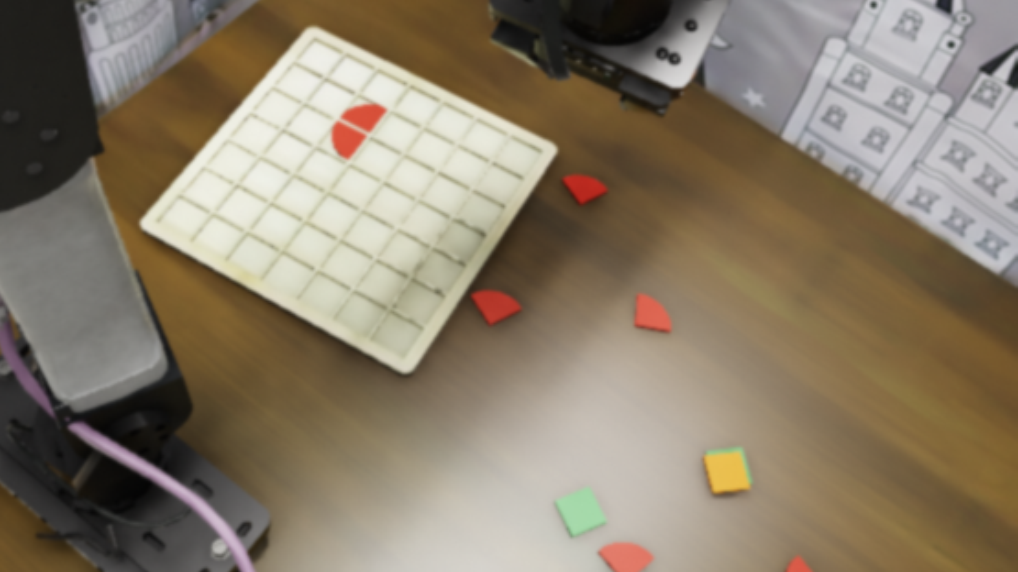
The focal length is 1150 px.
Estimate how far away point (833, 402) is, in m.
0.772
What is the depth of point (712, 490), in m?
0.727
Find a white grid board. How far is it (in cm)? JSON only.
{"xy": [277, 224], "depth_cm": 80.9}
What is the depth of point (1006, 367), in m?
0.794
